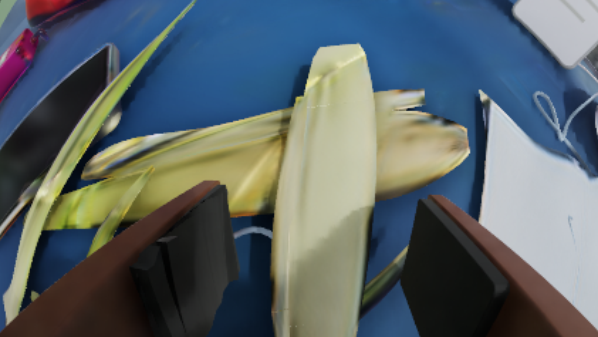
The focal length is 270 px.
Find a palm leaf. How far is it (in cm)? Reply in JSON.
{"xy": [306, 305], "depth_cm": 7.2}
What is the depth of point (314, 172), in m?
0.09
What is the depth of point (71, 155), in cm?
8.6
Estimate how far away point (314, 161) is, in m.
0.09
